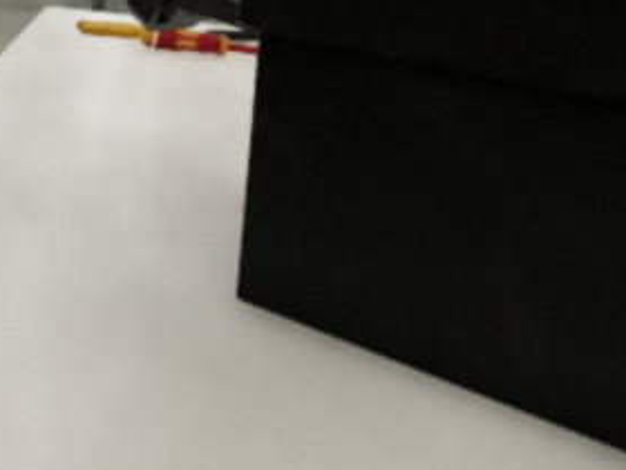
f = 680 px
Depth reading at pixel [282, 450]? Measure in mm. Leave out the unit.
208
Does pixel [396, 213] sit beyond the 500 mm mark from the camera?
No
depth from camera for pixel [139, 448]
Measure in mm. Leave out the unit.
192
